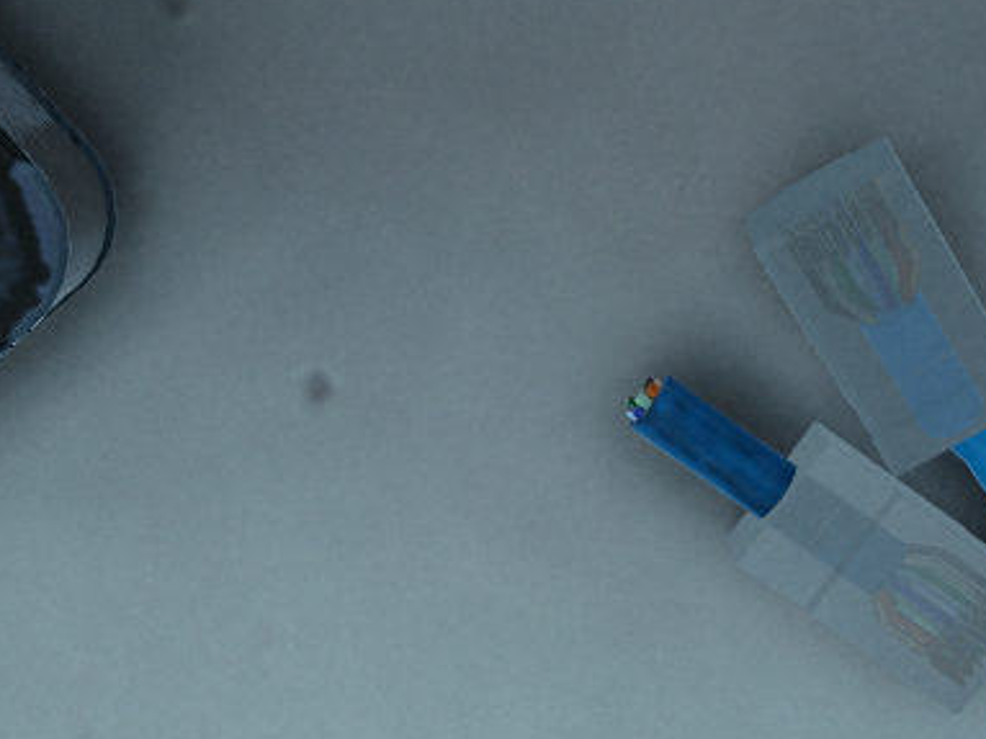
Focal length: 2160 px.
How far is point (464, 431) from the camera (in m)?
0.17
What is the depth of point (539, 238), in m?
0.17
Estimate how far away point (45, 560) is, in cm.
17.0
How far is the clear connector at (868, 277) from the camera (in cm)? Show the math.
Real span: about 2.3 cm
Edge pixels: (809, 175), (962, 440)
Span in pixels = sqrt((962 - 809)^2 + (440 - 175)^2) = 306 px
Depth = focal length * real span / span in pixels = 2160 * 2.3 / 306 = 16.2 cm
